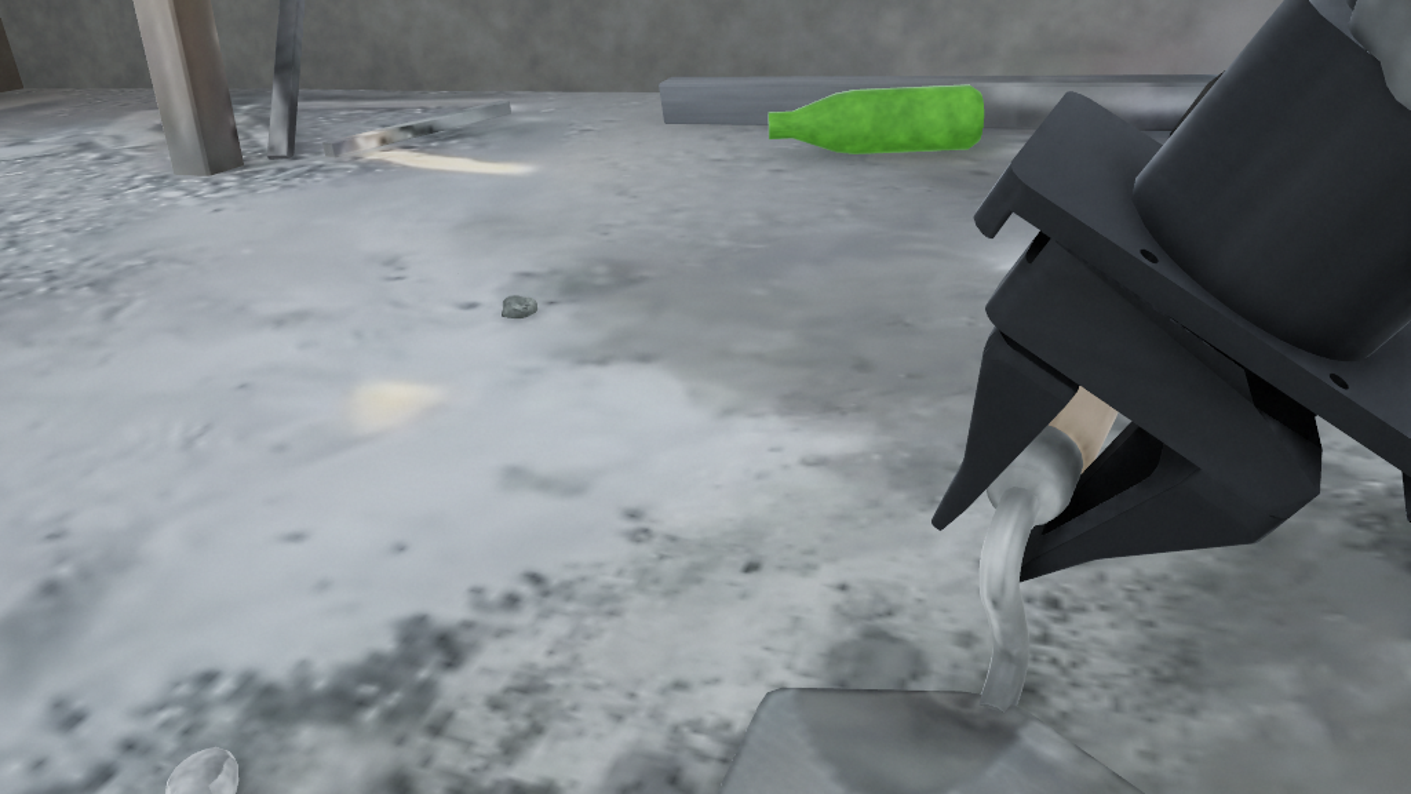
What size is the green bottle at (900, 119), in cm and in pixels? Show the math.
Physical size ≈ 21.9 cm
Edges: (769, 125), (983, 116)
Size in pixels = √((983 − 769)² + (125 − 116)²) = 214 px
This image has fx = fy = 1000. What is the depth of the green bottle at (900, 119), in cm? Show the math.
Distance = focal length × physical size ÷ size in pixels = 1000 × 21.9 ÷ 214 = 102.3 cm
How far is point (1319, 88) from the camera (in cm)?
16.6
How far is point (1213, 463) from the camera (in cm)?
19.5
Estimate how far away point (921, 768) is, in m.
0.251
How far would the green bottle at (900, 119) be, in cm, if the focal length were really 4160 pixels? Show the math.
Distance = focal length × physical size ÷ size in pixels = 4160 × 21.9 ÷ 214 = 425.7 cm
